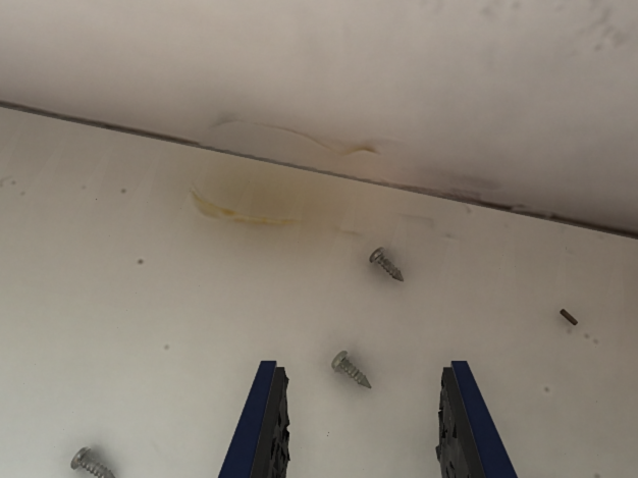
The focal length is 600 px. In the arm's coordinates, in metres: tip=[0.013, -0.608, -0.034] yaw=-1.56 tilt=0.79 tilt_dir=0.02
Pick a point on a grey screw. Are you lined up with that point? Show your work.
Grey screw: at (106, 476)
Going straight down, the gripper lands at: (361, 439)
Gap right in the picture ≈ -0.076 m
Gap up in the picture ≈ -0.011 m
Picture right, in the arm's axes = (cos(yaw), sin(yaw)) = (cos(-1.56), sin(-1.56)) = (0.011, -1.000)
Picture up, in the arm's axes = (-sin(yaw), cos(yaw)) = (1.000, 0.011)
Move = gap right * picture right + gap up * picture up = -0.076 * (0.011, -1.000) + (-0.011) * (1.000, 0.011) = (-0.012, 0.076) m
Target = tip + move = (0.013, -0.608) + (-0.012, 0.076) = (0.001, -0.532) m
Distance to move = sqrt((-0.012)^2 + 0.076^2) = 0.077 m
Lined up (within 0.02 m)? 0.077 >= 0.02, so no
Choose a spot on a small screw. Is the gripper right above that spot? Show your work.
Small screw: at (343, 363)
Going straight down, the gripper lands at: (361, 439)
Gap right in the picture ≈ -0.006 m
Gap up in the picture ≈ 0.022 m
Picture right, in the arm's axes = (cos(yaw), sin(yaw)) = (cos(-1.56), sin(-1.56)) = (0.011, -1.000)
Picture up, in the arm's axes = (-sin(yaw), cos(yaw)) = (1.000, 0.011)
Move = gap right * picture right + gap up * picture up = -0.006 * (0.011, -1.000) + 0.022 * (1.000, 0.011) = (0.022, 0.006) m
Target = tip + move = (0.013, -0.608) + (0.022, 0.006) = (0.035, -0.602) m
Distance to move = sqrt(0.022^2 + 0.006^2) = 0.023 m
Lined up (within 0.02 m)? 0.023 >= 0.02, so no
